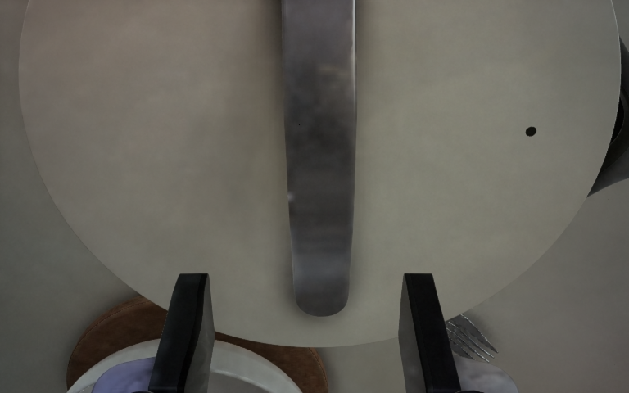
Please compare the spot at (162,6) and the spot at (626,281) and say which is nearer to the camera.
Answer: For the spot at (162,6) versus the spot at (626,281), closer to the camera is the spot at (162,6).
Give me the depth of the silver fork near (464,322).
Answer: Judging by eye, the silver fork near (464,322) is 43.5 centimetres from the camera.
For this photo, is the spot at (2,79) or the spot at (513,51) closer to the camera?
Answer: In the comparison between the spot at (2,79) and the spot at (513,51), the closer to the camera is the spot at (513,51).
